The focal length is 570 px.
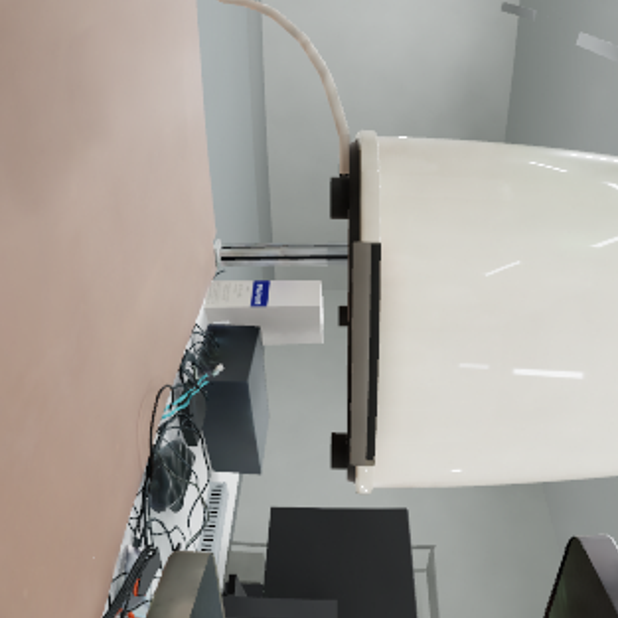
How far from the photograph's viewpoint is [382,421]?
174 mm

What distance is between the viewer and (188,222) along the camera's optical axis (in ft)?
3.441

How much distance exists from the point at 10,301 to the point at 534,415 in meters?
0.442

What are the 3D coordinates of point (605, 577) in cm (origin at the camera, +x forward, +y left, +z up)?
(6.5, -4.0, -3.6)

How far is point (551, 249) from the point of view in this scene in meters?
0.161

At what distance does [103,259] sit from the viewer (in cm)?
66.5

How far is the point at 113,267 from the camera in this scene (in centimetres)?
69.7

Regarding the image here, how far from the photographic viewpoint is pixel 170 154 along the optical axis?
0.921 meters

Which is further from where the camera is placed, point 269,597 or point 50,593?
point 269,597

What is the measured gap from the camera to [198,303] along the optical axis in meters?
1.139

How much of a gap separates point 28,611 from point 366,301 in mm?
479

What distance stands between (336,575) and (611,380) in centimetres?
120.1

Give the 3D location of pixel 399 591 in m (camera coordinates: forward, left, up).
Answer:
(1.170, -0.200, -0.634)

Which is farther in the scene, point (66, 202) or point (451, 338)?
point (66, 202)

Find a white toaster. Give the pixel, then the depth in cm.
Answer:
[457, 279], 16.2 cm

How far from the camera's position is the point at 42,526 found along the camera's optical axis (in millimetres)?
487

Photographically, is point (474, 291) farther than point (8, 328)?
No

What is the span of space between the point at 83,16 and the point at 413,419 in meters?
0.599
